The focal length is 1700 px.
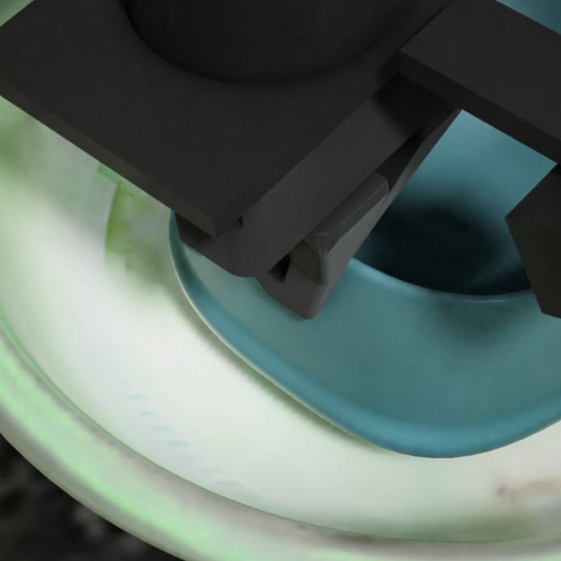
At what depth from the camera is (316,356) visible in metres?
0.425

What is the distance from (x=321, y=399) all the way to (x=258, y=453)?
0.137ft

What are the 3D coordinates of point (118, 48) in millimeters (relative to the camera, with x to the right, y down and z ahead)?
(-31, -44, 323)

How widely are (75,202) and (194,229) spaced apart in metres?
0.178

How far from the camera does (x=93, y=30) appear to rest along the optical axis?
326mm

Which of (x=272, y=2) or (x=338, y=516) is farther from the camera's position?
(x=338, y=516)

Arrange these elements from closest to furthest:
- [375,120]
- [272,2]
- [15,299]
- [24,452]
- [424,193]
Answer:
1. [272,2]
2. [375,120]
3. [24,452]
4. [15,299]
5. [424,193]

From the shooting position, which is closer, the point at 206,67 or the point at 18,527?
the point at 206,67

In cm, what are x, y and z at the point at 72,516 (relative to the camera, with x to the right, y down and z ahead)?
(-5.7, 6.5, 46.9)

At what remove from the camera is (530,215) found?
0.937 feet

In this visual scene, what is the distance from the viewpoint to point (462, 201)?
18.62 inches

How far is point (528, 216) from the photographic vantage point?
286 mm

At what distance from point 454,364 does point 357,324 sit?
0.98 inches

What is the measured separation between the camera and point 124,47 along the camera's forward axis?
0.323 m

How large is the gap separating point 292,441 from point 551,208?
0.203 m

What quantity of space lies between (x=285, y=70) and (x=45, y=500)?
199mm

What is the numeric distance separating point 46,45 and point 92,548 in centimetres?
18.2

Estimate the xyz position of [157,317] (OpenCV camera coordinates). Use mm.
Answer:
(-36, 11, 494)

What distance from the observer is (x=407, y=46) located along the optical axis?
0.298 meters

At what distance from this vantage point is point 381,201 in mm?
340

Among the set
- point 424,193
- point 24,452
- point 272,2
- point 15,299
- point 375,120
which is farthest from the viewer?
point 424,193

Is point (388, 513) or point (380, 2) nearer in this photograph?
point (380, 2)

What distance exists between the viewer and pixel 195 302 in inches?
17.89
